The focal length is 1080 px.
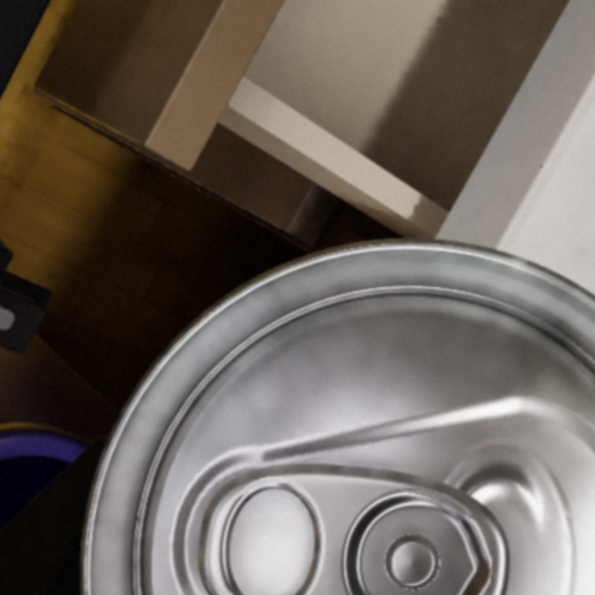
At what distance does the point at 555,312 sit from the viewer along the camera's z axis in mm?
92

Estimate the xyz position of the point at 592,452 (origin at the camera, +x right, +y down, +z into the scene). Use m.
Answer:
(0.025, 0.013, 0.090)

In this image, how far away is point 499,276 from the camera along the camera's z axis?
9.2 cm

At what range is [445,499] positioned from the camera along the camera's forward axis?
87 mm

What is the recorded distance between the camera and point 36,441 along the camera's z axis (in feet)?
2.339

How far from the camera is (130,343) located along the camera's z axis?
1280mm

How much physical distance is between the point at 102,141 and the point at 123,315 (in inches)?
7.92

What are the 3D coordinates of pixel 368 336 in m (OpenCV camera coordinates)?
(0.006, 0.003, 0.092)

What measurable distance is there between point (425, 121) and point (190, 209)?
74.0cm

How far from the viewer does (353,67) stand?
524 millimetres

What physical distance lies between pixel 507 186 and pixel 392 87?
0.514 feet

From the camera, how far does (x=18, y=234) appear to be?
46.79 inches

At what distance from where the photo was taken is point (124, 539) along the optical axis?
0.091 metres

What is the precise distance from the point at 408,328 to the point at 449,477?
0.043 feet

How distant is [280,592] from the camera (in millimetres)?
88

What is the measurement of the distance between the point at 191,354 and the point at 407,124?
0.468 meters

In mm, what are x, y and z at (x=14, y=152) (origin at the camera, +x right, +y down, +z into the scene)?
(-294, -150, 1163)
